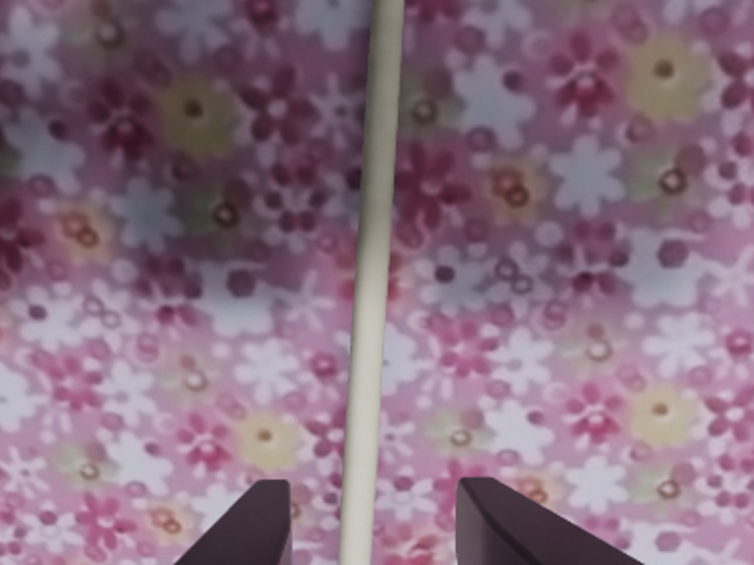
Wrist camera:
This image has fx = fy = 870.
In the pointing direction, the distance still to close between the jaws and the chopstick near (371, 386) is 4cm.
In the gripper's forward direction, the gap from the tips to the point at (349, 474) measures 5cm.
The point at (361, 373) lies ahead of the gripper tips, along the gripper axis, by 4cm.
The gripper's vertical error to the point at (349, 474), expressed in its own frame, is 2cm down.
